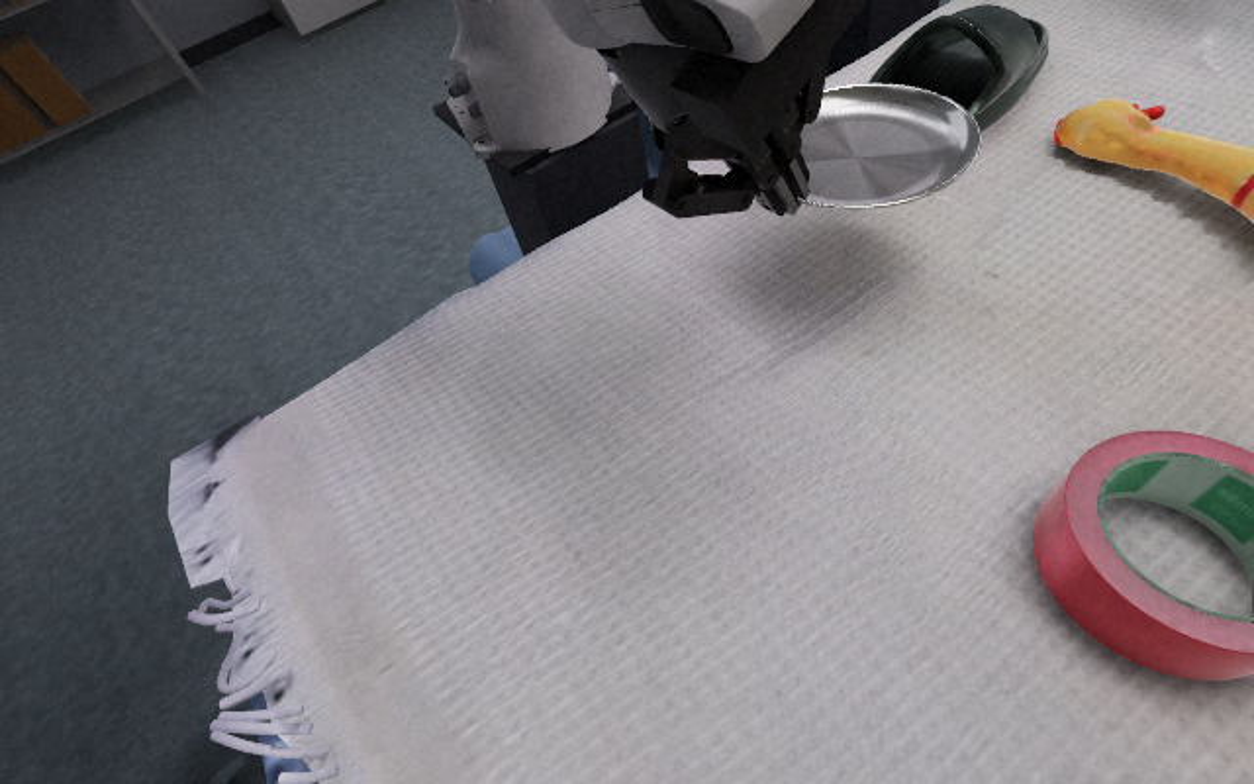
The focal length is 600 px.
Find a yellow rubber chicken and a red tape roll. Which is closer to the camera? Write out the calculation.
Yellow rubber chicken: pixel (1188, 153), depth ≈ 40.9 cm
Red tape roll: pixel (1186, 634), depth ≈ 23.8 cm
Comparison: 23.8 < 40.9
Closer: red tape roll
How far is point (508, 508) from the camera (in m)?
0.379
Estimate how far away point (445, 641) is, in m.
0.336
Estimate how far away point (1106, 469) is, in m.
0.282
